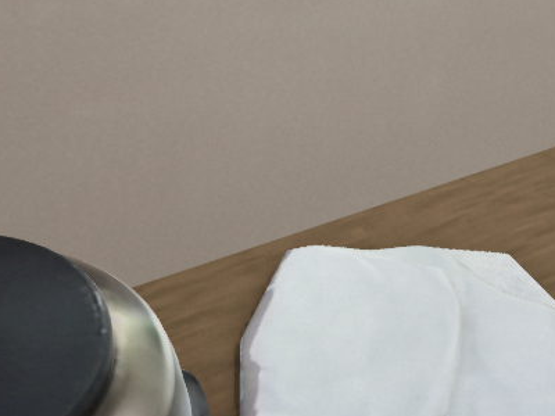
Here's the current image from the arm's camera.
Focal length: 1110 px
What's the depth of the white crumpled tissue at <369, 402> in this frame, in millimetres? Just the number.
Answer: 373
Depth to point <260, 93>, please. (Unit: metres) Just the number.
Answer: 0.791
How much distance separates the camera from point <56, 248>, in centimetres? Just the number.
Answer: 77.5
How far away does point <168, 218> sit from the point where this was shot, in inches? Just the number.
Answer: 31.8
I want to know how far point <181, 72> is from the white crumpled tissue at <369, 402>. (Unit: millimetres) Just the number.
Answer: 420
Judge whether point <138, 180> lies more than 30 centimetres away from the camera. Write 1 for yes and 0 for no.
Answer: 1
